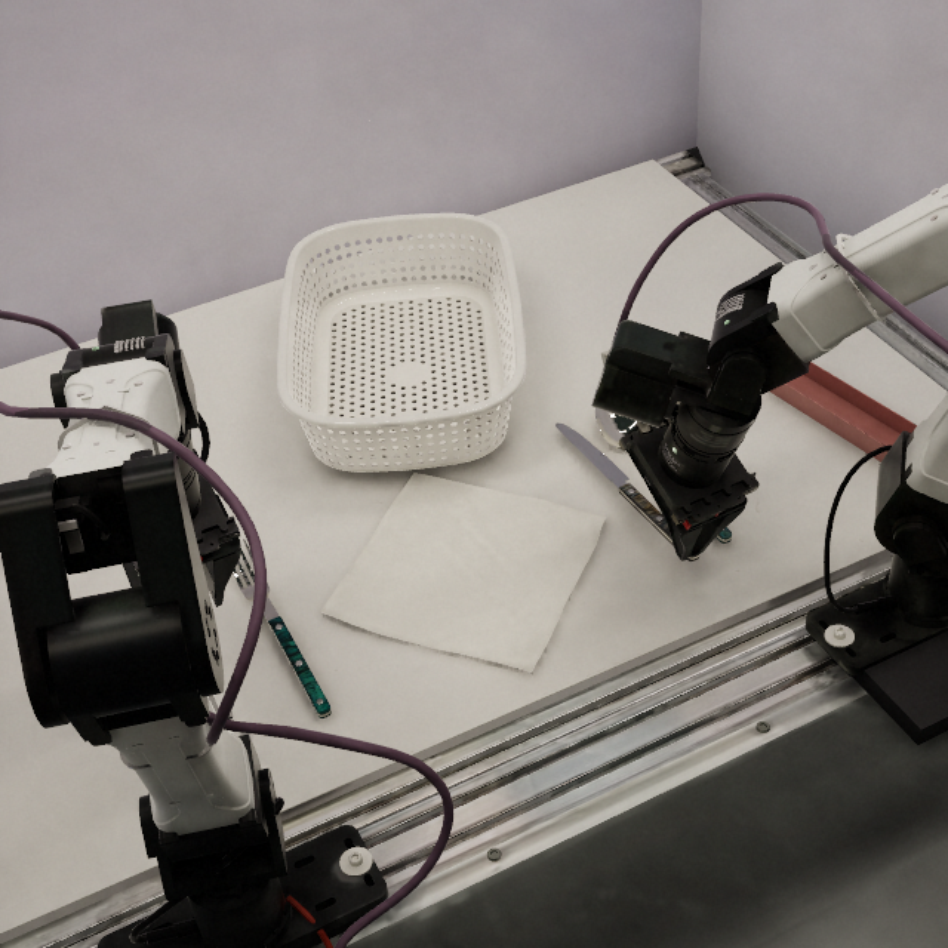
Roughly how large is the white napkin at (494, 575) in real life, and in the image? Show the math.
Physical size ≈ 19.7 cm
Edges: (368, 542), (568, 595)
Apparent size = sqrt((568 - 368)^2 + (595 - 542)^2) = 207 px
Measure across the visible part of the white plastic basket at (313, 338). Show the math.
Physical size ≈ 24.5 cm
Edges: (278, 348), (524, 337)
Apparent size = sqrt((524 - 278)^2 + (348 - 337)^2) = 246 px
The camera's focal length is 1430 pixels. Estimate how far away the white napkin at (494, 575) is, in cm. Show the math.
Depth = focal length * physical size / apparent size = 1430 * 19.7 / 207 = 136.1 cm
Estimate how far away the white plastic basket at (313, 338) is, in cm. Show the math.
Depth = focal length * physical size / apparent size = 1430 * 24.5 / 246 = 142.4 cm
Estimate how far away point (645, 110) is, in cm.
180.0
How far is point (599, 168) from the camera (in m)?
1.820
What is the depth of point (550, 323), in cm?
157.5
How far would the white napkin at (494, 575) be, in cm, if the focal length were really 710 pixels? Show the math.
Depth = focal length * physical size / apparent size = 710 * 19.7 / 207 = 67.6 cm
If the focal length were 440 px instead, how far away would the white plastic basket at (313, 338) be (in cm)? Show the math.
Depth = focal length * physical size / apparent size = 440 * 24.5 / 246 = 43.8 cm
